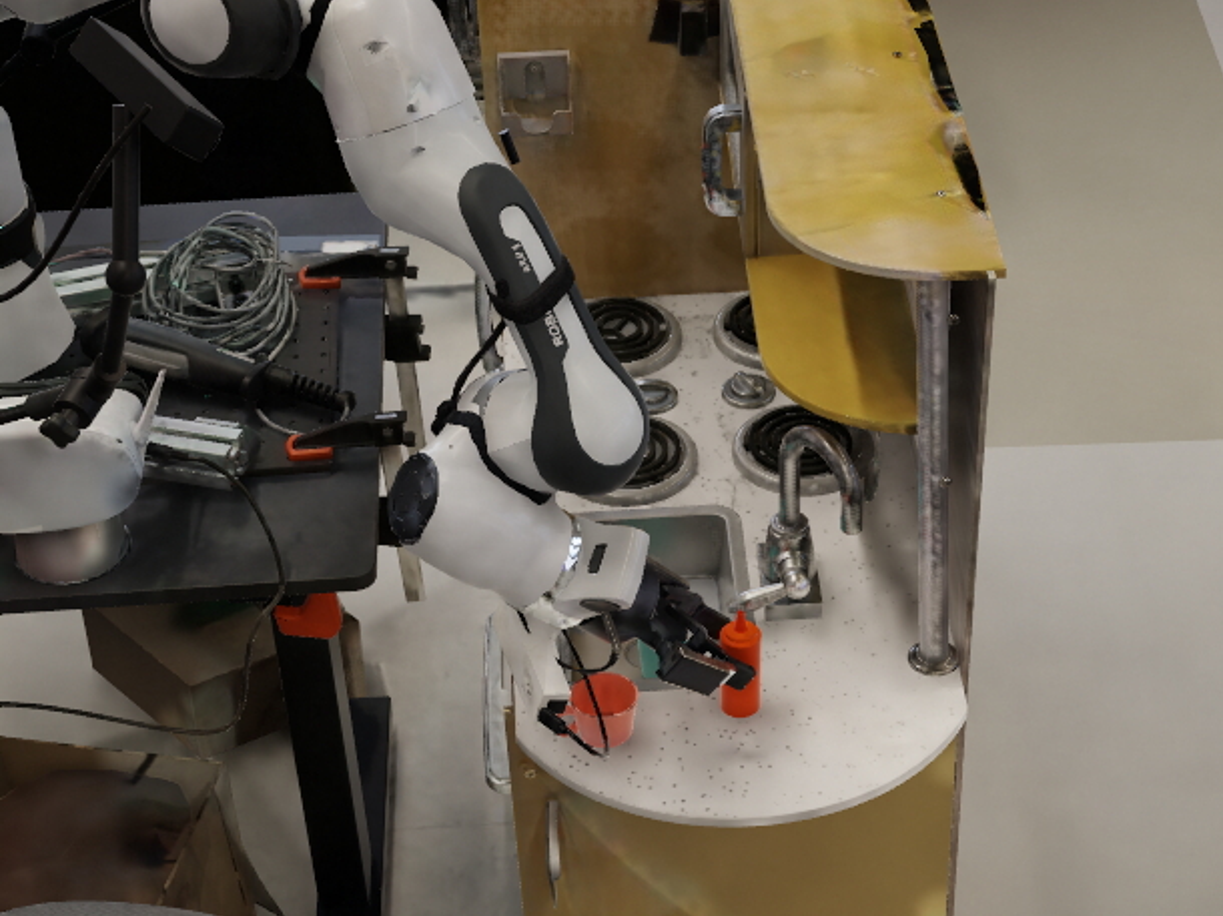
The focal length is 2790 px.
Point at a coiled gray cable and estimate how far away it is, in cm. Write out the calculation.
Pixel: (209, 229)
Endpoints: (164, 253), (288, 299)
Size in pixels = √((288 - 164)² + (299 - 253)²) = 132 px
Physical size ≈ 11.9 cm
Distance = focal length · physical size / size in pixels = 2790 · 11.9 / 132 = 251.5 cm
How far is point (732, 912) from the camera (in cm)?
256.7
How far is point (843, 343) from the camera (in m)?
2.358
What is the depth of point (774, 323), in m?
2.381
